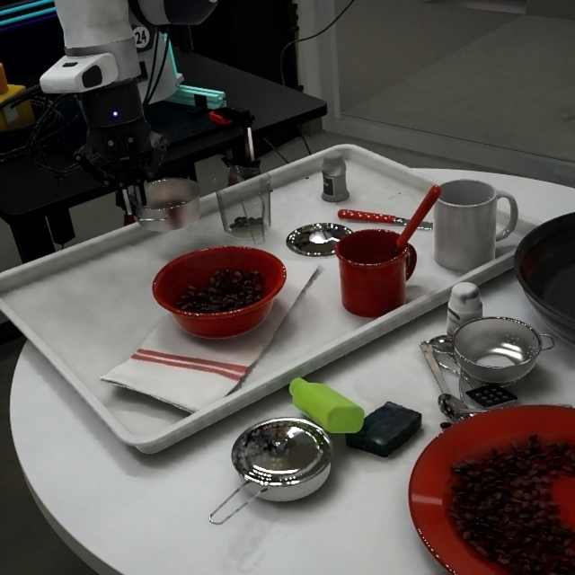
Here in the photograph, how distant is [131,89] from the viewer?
3.797ft

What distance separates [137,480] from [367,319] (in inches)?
13.91

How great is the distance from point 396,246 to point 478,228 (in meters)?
0.124

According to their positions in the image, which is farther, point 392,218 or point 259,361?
point 392,218

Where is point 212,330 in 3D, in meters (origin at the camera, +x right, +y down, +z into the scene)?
(-0.088, 0.050, 1.072)

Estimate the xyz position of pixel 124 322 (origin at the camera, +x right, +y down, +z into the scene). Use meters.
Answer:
(-0.205, 0.045, 1.156)

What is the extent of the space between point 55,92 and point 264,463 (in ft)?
1.751

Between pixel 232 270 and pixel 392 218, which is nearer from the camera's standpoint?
pixel 232 270

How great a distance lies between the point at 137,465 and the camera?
93.4cm

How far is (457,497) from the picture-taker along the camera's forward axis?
83.8 cm

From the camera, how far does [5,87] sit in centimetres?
155.4

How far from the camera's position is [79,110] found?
1.536 meters

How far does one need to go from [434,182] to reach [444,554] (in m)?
0.715

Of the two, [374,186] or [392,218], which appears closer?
[392,218]

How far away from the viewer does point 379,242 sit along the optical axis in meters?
1.148

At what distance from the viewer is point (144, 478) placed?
0.917m

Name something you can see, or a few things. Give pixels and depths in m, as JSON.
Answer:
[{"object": "white mug", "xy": [473, 224], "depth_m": 1.153}, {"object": "grey shaker", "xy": [335, 184], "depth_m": 1.384}, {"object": "steel pot", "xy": [164, 205], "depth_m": 1.289}]

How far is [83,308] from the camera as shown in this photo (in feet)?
3.916
